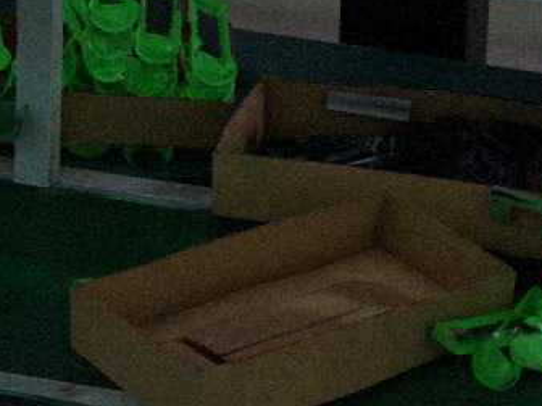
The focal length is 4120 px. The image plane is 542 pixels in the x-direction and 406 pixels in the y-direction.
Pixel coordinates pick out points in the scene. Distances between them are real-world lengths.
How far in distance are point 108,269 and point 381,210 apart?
29.2 centimetres

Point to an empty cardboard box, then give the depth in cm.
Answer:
[313,285], 423.9 cm

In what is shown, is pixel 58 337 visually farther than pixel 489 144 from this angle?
No

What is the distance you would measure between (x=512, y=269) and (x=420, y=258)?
0.466ft

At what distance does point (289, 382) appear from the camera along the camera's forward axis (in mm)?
4004

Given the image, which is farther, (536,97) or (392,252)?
(536,97)

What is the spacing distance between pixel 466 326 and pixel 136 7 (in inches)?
22.75

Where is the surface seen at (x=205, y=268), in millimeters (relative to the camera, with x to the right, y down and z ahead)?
(-66, 66, 4163)

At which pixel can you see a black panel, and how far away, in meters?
[431,152], 4.448 meters

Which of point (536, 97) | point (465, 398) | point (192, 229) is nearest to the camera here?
point (465, 398)

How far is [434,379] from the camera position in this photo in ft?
13.520

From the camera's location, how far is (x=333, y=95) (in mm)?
4527

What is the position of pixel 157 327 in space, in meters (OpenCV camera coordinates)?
(-0.114, 0.126, 4.136)

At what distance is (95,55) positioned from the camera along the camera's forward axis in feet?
14.506

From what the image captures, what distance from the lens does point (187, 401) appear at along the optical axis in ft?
12.970

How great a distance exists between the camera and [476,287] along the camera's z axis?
13.558ft

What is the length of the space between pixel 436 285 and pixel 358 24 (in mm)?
807

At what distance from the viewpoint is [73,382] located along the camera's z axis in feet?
13.440

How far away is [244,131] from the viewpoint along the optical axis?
4481 millimetres
